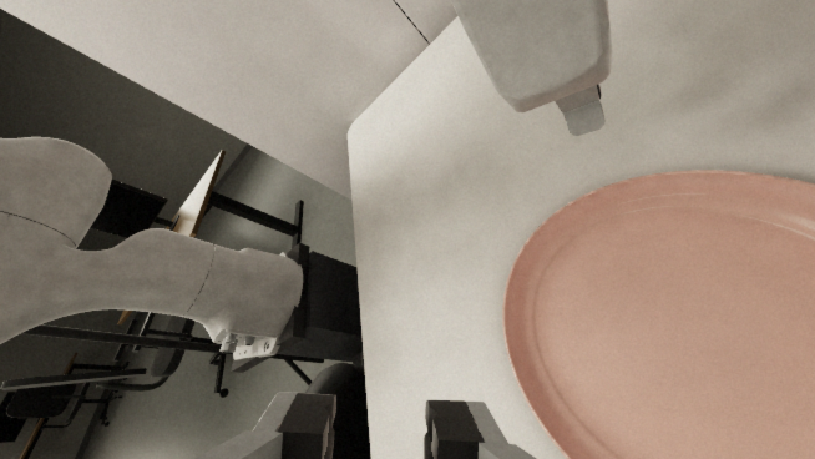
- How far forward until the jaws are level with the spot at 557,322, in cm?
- about 14.7 cm
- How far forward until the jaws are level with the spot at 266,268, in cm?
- about 39.8 cm
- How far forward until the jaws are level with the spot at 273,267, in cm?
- about 40.9 cm
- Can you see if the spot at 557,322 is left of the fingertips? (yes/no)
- no
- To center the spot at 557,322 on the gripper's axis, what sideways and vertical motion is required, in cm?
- right: 13.3 cm / down: 2.1 cm
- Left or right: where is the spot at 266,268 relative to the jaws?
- left
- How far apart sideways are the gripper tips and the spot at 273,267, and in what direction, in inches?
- left: 7.2 in
